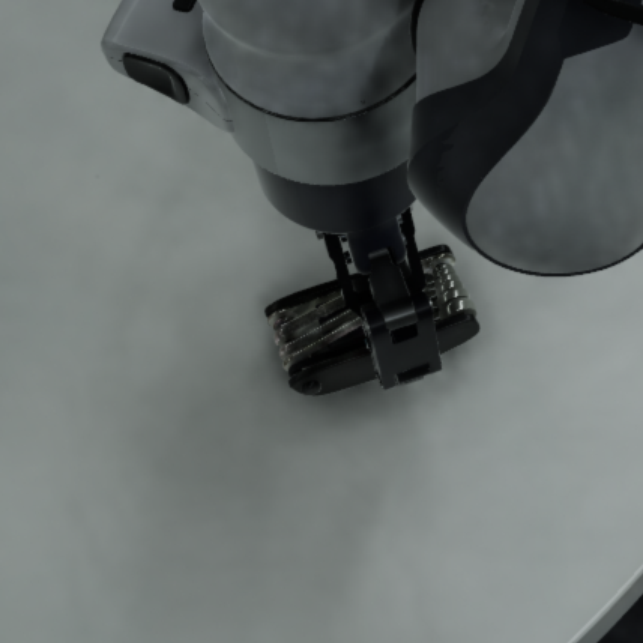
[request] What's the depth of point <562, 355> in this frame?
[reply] Approximately 1.30 metres.
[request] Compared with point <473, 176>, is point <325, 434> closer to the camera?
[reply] No.
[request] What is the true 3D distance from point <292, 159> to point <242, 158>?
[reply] Approximately 0.27 metres.
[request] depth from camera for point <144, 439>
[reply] Approximately 1.30 metres.
